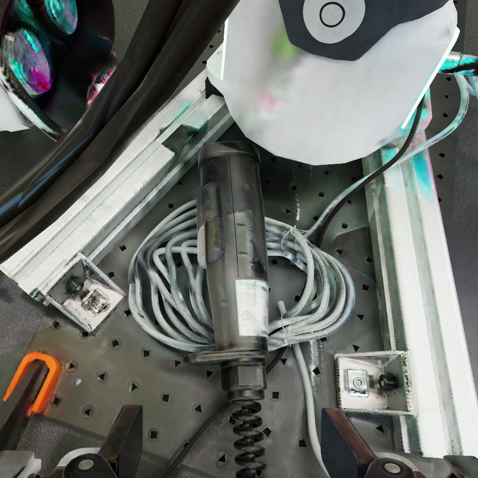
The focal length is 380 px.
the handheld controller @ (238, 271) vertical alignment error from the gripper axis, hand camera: Up: 5 cm
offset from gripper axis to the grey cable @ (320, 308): Right: 7 cm; up: 2 cm
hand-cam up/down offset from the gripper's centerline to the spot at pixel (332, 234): Up: 8 cm
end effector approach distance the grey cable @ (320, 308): 11 cm
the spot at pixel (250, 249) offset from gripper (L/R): Right: 2 cm
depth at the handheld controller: 26 cm
